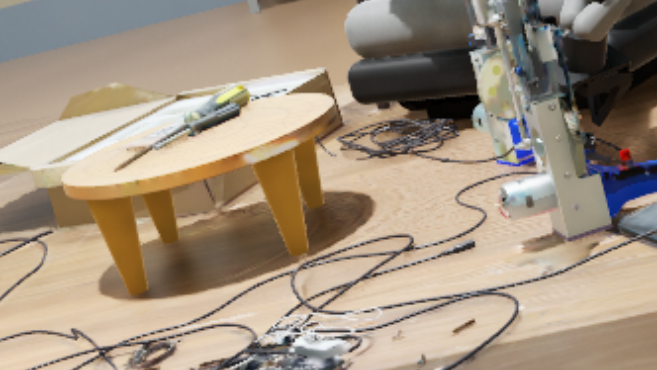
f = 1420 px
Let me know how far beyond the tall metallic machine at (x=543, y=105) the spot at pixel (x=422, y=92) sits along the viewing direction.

about 0.66 meters

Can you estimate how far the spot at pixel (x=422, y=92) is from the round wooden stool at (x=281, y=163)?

about 0.49 meters

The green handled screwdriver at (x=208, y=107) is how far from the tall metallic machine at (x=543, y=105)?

about 0.54 meters

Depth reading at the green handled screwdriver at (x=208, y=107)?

about 1.82 meters

